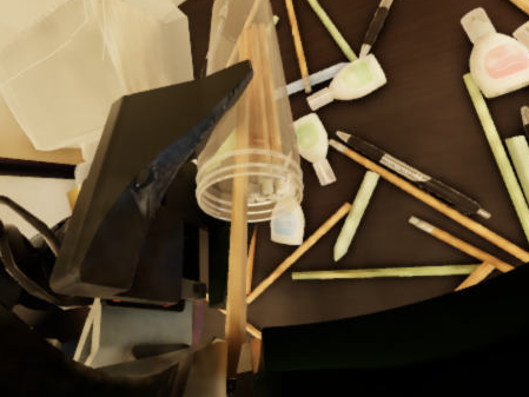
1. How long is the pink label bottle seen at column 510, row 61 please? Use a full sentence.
A ruler laid along the pink label bottle seen at column 510, row 61 would read about 55 mm.
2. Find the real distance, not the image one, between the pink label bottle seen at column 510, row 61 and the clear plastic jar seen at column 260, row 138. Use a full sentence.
Between the pink label bottle seen at column 510, row 61 and the clear plastic jar seen at column 260, row 138, the distance is 238 mm.
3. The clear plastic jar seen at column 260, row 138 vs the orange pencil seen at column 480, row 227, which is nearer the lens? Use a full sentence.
Of the two, the clear plastic jar seen at column 260, row 138 and the orange pencil seen at column 480, row 227, the one nearest the camera is the clear plastic jar.
